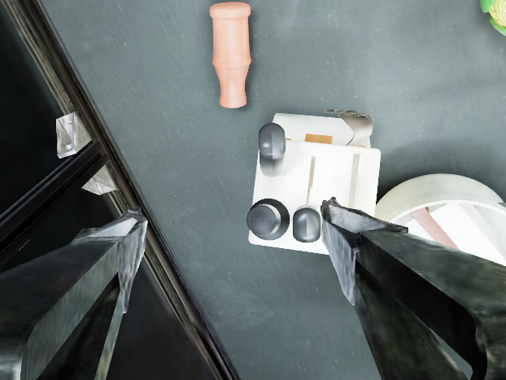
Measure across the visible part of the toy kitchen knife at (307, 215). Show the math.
True size: about 1.3 cm
Edge pixels: (292, 215), (320, 215)
Size in the image = 320 - 292 = 28 px
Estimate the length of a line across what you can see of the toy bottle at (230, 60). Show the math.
True size: about 7.7 cm
Edge pixels: (230, 2), (231, 108)
Size in the image = sqrt((231 - 230)^2 + (108 - 2)^2) = 106 px
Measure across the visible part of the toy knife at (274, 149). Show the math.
True size: about 1.3 cm
Edge pixels: (258, 149), (285, 149)
Size in the image = 285 - 258 = 27 px
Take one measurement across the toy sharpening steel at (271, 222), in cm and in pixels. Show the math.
True size: about 2.5 cm
Edge pixels: (253, 204), (283, 234)
Size in the image = sqrt((283 - 253)^2 + (234 - 204)^2) = 42 px
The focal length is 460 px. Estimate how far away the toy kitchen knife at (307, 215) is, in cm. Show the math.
Distance from the camera = focal length * true size / size in the image = 460 * 1.3 / 28 = 21.4 cm
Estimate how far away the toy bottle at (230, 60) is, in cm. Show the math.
Distance from the camera = focal length * true size / size in the image = 460 * 7.7 / 106 = 33.4 cm
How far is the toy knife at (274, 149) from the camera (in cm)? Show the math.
Distance from the camera = focal length * true size / size in the image = 460 * 1.3 / 27 = 22.1 cm
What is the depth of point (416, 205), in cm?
32.5
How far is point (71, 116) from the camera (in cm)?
39.1
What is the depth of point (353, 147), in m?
0.267
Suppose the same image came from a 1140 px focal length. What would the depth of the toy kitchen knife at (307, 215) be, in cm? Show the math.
Distance from the camera = focal length * true size / size in the image = 1140 * 1.3 / 28 = 52.9 cm
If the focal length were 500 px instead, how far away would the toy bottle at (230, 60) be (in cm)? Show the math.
Distance from the camera = focal length * true size / size in the image = 500 * 7.7 / 106 = 36.3 cm
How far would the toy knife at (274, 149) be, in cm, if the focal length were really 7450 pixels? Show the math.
Distance from the camera = focal length * true size / size in the image = 7450 * 1.3 / 27 = 358.7 cm
